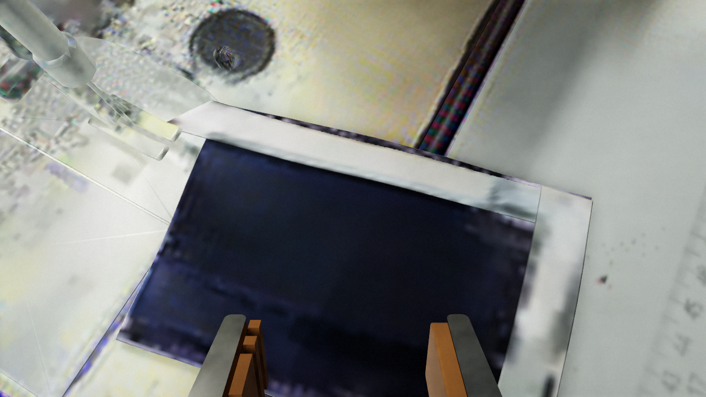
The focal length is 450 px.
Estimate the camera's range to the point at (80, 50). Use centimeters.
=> 9.1 cm
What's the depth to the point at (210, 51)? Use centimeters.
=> 13.9 cm
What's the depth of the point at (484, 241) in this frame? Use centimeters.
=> 11.8 cm
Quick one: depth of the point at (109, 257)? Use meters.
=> 0.119 m
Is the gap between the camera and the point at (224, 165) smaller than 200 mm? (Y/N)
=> Y
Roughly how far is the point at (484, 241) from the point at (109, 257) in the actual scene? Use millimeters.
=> 100 mm
